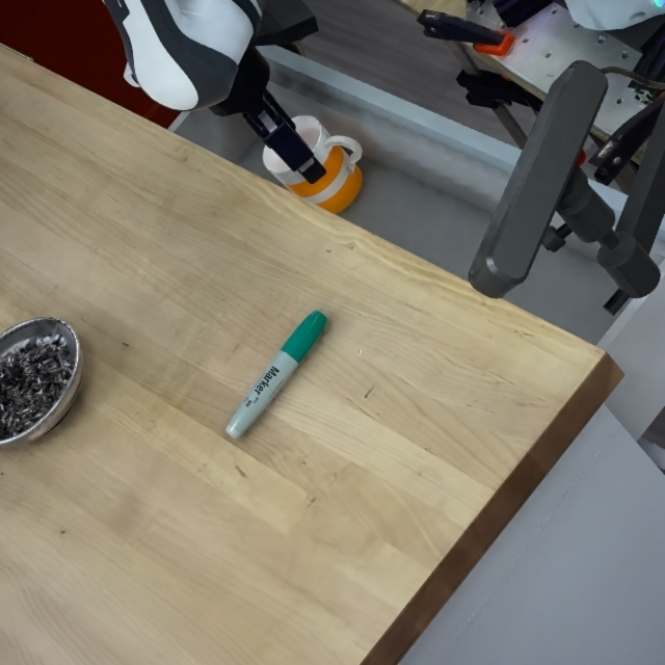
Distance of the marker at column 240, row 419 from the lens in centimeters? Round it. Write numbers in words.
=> Two hundred forty centimetres
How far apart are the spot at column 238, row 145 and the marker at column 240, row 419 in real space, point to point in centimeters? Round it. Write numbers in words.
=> Fifty-six centimetres
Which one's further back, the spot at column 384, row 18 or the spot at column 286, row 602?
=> The spot at column 384, row 18
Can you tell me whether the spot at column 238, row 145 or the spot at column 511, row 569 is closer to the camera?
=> The spot at column 511, row 569
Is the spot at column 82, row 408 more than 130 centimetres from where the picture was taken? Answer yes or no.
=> Yes
